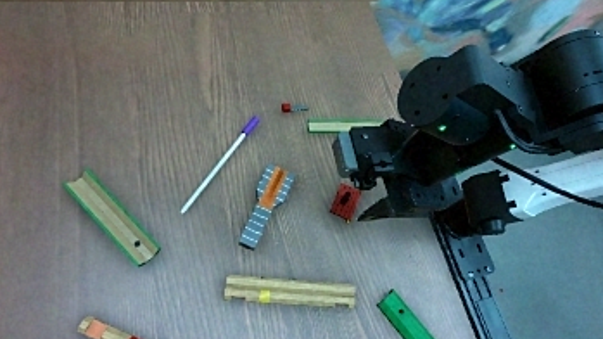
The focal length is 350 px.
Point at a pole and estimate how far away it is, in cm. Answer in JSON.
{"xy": [253, 121], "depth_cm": 63.2}
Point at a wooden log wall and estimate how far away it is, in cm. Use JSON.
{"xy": [296, 289], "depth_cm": 52.8}
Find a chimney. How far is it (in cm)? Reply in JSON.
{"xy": [275, 184], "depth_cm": 59.1}
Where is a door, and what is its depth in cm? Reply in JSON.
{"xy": [348, 203], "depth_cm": 61.8}
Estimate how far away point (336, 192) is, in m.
0.629
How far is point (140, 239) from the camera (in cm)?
50.8
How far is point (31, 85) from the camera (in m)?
0.578
